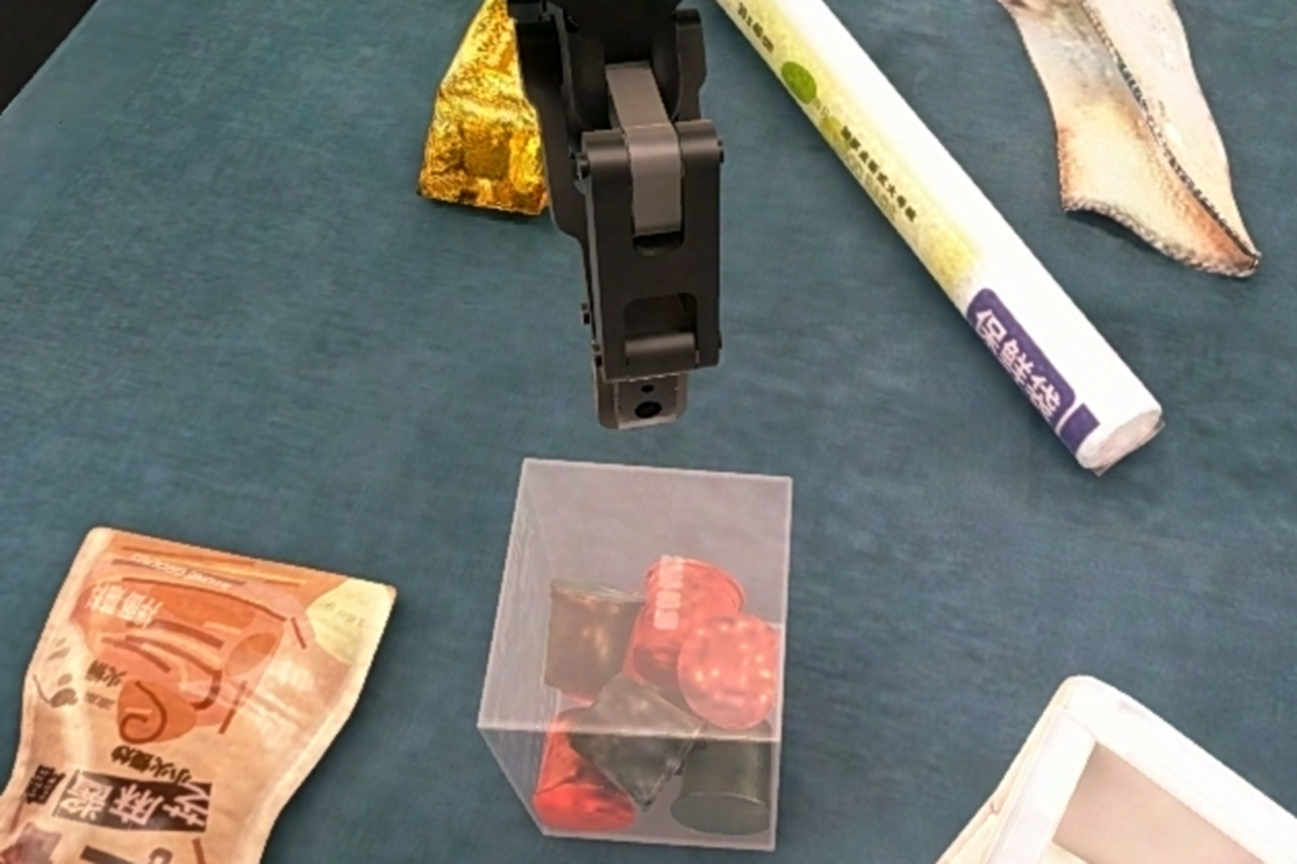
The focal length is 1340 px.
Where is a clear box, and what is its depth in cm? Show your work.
Position in the image: (679, 568)
Endpoints: (490, 643), (783, 664)
Size in the image = √((783 - 490)² + (664 - 643)²) = 294 px
Real size ≈ 7.9 cm
Depth = focal length × real size / size in the image = 1340 × 7.9 / 294 = 36.0 cm
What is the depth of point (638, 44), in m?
0.260
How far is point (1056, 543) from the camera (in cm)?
52.2
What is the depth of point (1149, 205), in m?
0.617
